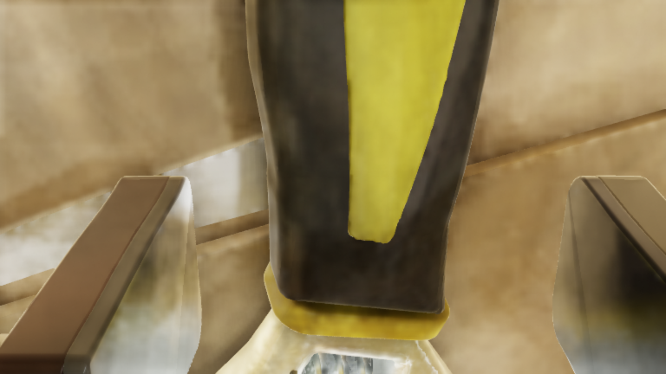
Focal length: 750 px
Q: What's the depth of the surface at x=91, y=67 in this frame?
A: 91 mm
Q: What's the depth of the surface at x=167, y=319 in this frame?
A: 73 mm
Q: What's the depth of the surface at x=101, y=162 in this frame?
A: 98 mm
Q: What's the depth of the surface at x=264, y=3 in this frame?
A: 75 mm
Q: What's the depth of the surface at x=388, y=203 in this frame?
A: 89 mm
